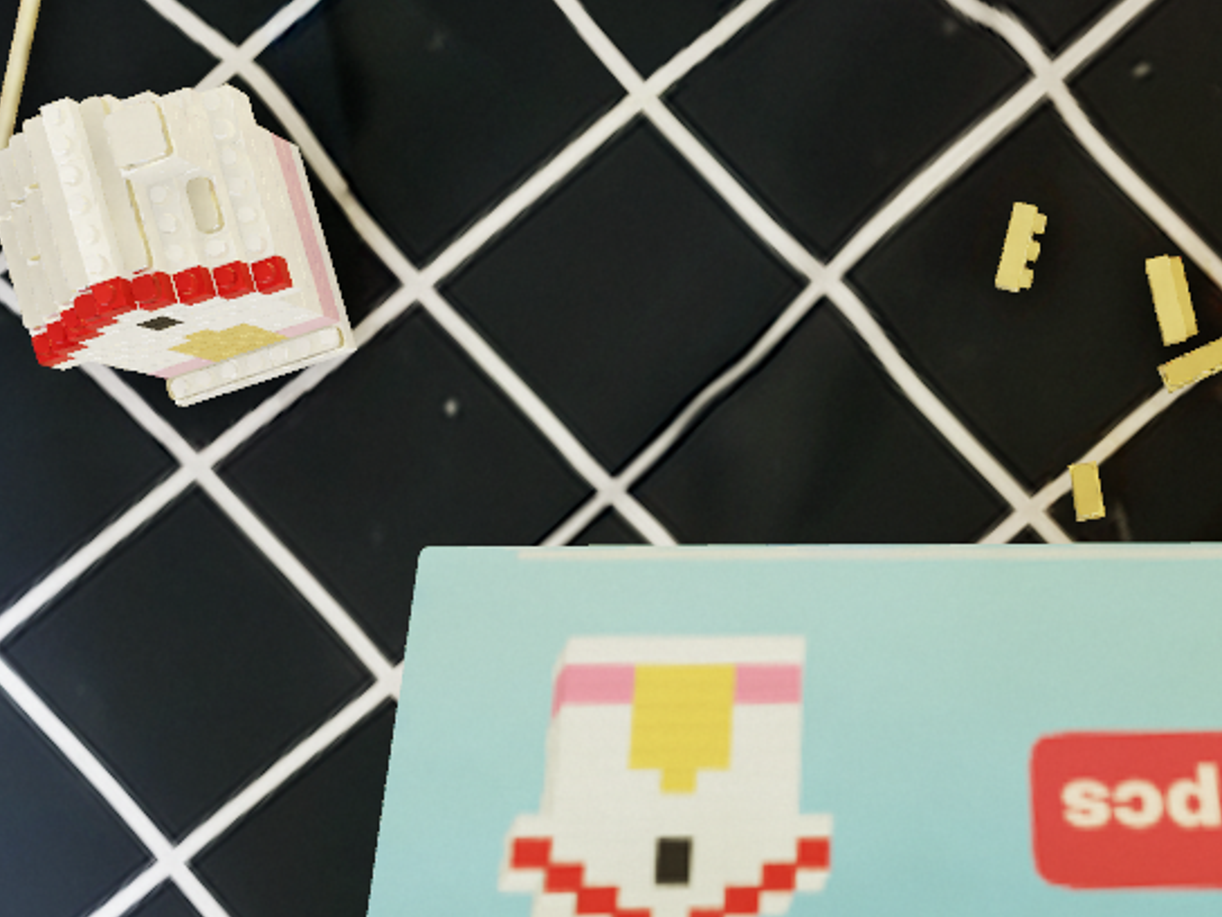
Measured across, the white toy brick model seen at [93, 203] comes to 1.7 inches.
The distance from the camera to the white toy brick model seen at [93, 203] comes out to 9.7 inches.
